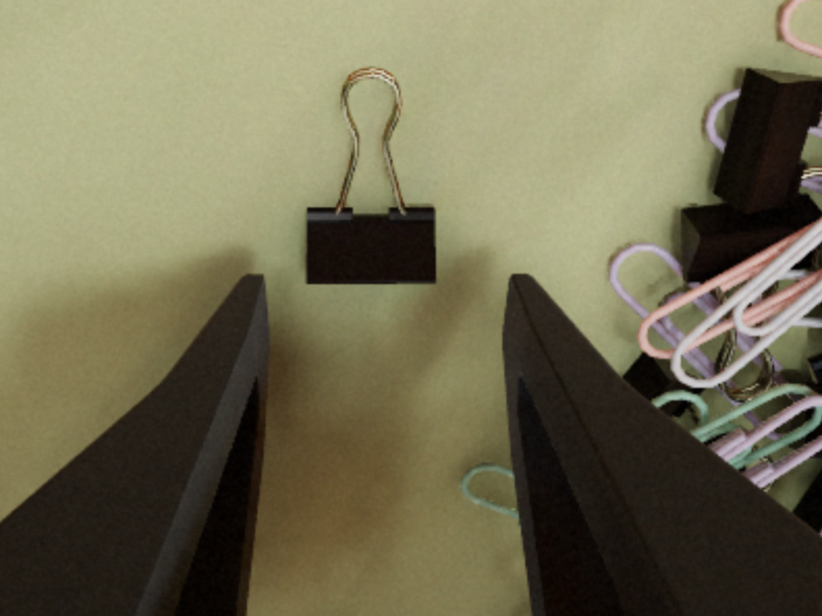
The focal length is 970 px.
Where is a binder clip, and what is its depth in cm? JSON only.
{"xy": [364, 247], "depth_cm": 15.0}
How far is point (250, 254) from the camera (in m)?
0.156
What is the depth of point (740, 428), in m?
0.153
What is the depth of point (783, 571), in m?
0.077
